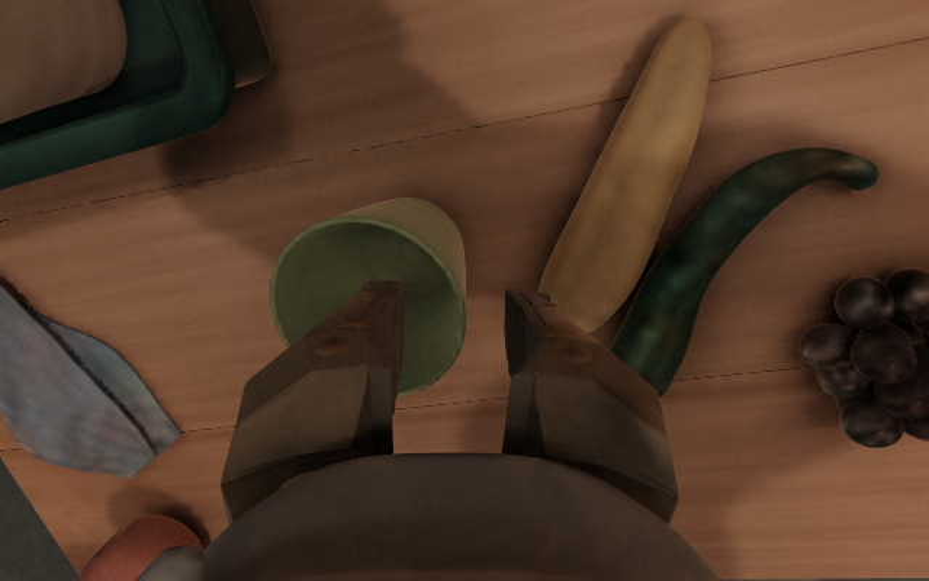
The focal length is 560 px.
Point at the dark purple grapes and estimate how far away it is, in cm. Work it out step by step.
Pixel: (860, 372)
Edge pixels: (863, 277), (863, 445)
Apparent size = 445 - 277 = 168 px
True size: about 7.8 cm
Distance = focal length * true size / apparent size = 560 * 7.8 / 168 = 26.0 cm
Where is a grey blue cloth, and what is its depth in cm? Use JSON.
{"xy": [76, 429], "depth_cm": 38.0}
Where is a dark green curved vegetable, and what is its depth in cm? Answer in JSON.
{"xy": [719, 221], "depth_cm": 24.1}
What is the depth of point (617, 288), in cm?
24.3
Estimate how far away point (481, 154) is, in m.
0.267
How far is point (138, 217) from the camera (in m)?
0.313
